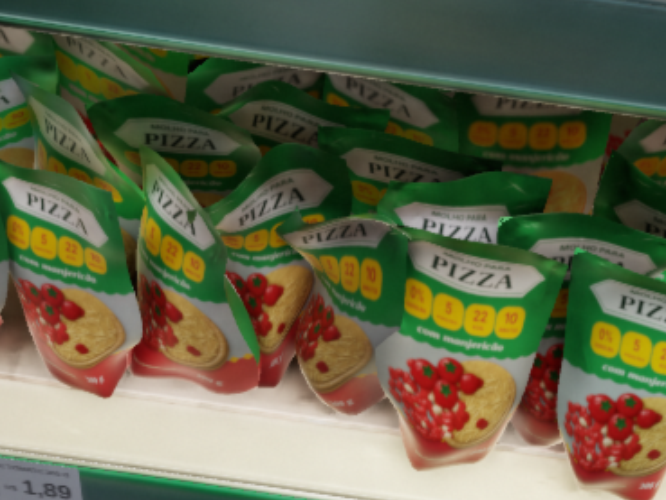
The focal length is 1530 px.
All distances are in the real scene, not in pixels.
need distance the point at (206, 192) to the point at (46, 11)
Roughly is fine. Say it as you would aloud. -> twenty-five centimetres
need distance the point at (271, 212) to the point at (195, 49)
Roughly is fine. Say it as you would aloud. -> nineteen centimetres
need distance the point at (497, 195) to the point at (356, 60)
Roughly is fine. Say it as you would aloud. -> eighteen centimetres
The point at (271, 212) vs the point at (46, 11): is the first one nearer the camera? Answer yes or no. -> no
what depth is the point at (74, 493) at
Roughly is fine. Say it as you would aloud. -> ninety-six centimetres
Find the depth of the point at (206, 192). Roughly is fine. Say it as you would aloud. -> ninety-four centimetres
